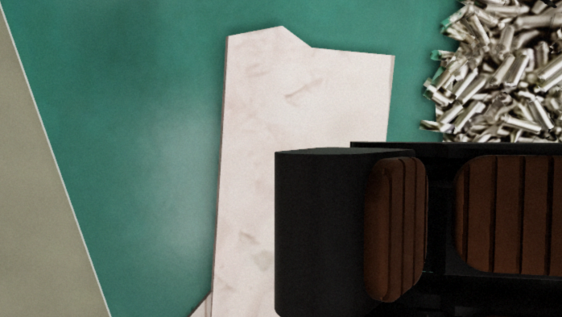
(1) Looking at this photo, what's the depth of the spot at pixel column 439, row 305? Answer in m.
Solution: The depth is 0.066 m.
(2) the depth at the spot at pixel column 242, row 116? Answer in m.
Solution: That's 0.180 m.
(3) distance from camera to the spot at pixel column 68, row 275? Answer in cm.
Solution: 88.5 cm, roughly.
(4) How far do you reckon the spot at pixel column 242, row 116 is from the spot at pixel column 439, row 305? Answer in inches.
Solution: Around 5.0 in.
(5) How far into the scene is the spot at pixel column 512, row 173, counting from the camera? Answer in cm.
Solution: Looks like 6.1 cm.
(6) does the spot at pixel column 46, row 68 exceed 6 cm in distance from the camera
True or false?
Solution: True
